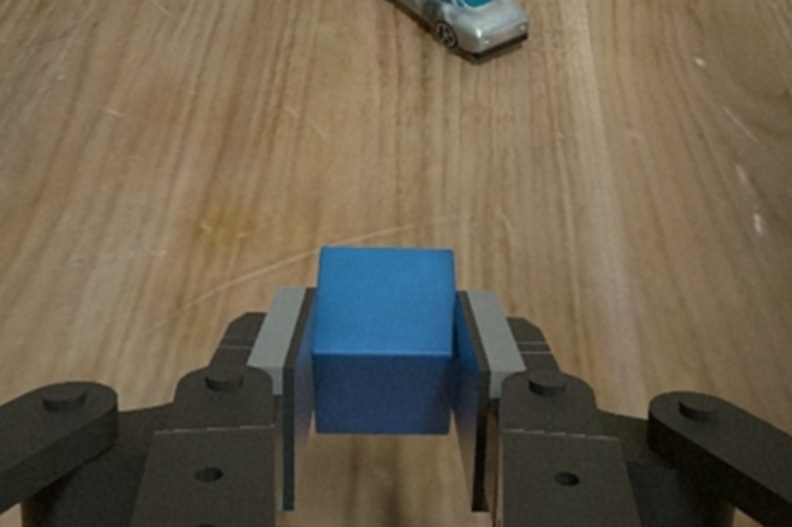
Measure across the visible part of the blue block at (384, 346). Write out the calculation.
Physical size ≈ 3.5 cm
Opposite edges: (384, 434), (386, 248)
Apparent size = √((386 - 384)² + (434 - 248)²) = 186 px
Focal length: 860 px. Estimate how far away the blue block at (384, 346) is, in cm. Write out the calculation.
Distance = focal length · physical size / apparent size = 860 · 3.5 / 186 = 16.2 cm
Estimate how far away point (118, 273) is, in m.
0.253
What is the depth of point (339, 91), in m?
0.322
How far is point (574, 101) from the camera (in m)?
0.328
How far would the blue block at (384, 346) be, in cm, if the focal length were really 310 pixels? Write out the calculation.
Distance = focal length · physical size / apparent size = 310 · 3.5 / 186 = 5.8 cm
